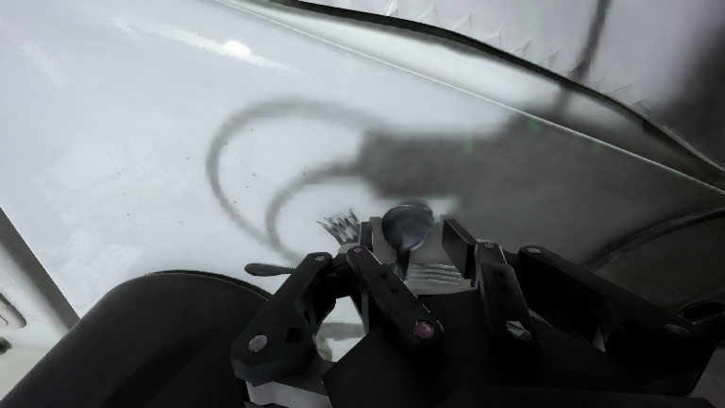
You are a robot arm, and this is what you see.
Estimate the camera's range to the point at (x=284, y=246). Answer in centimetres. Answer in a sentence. Looking through the camera, the point at (x=284, y=246) is about 20.2 cm away.
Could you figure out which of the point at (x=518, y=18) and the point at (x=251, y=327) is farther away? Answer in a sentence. In this photo, of the point at (x=518, y=18) and the point at (x=251, y=327), the more distant one is the point at (x=518, y=18).
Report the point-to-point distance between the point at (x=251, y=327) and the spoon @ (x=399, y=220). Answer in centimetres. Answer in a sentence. The vector from the point at (x=251, y=327) to the spoon @ (x=399, y=220) has a length of 12.8 cm.
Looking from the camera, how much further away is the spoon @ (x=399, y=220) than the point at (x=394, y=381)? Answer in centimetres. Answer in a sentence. The spoon @ (x=399, y=220) is more remote from the camera than the point at (x=394, y=381) by 12.2 cm.
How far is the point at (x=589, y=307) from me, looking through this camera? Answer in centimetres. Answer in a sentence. The point at (x=589, y=307) appears at a camera distance of 8.9 cm.
